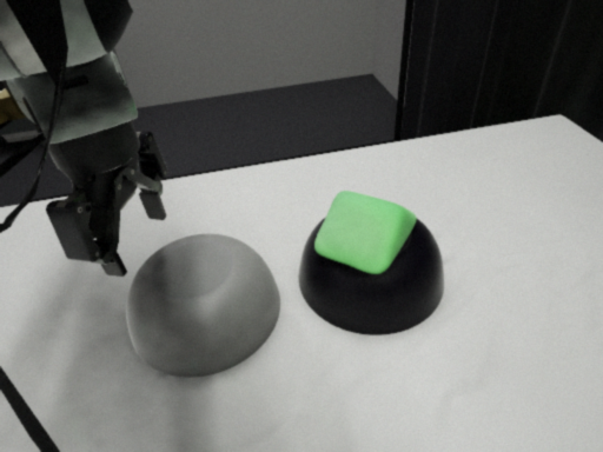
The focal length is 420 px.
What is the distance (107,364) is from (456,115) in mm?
1431

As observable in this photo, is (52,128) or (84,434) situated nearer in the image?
(52,128)

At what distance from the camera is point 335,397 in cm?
38.6

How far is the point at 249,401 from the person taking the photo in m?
0.39

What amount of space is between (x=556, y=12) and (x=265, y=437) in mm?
1146

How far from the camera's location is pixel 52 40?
0.520 ft

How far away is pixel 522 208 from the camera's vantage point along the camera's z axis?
1.868ft

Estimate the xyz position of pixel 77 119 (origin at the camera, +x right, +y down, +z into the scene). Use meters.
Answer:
(-0.152, -0.072, 0.283)

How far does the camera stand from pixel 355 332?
1.430ft

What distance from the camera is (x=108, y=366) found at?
42.6 centimetres

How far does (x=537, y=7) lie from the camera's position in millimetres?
1040

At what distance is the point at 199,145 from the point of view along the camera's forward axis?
227.8cm

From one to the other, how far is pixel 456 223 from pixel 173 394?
15.75 inches

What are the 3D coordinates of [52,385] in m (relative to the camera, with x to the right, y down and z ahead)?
(-0.247, 0.158, 0.415)

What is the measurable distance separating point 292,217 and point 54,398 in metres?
0.34

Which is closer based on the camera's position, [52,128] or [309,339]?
[52,128]

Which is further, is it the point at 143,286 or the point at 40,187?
the point at 40,187
